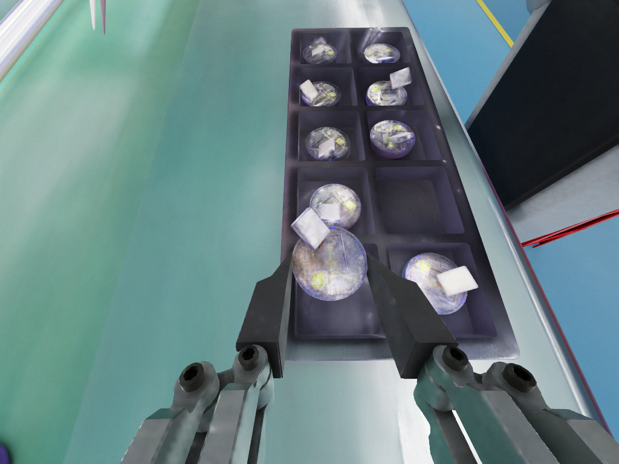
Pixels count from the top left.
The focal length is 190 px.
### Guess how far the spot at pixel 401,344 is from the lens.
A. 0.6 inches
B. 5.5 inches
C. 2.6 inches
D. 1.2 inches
C

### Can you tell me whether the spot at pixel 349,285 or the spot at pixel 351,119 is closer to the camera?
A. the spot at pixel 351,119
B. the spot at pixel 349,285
B

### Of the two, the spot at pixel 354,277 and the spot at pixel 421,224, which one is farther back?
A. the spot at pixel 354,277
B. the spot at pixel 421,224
B

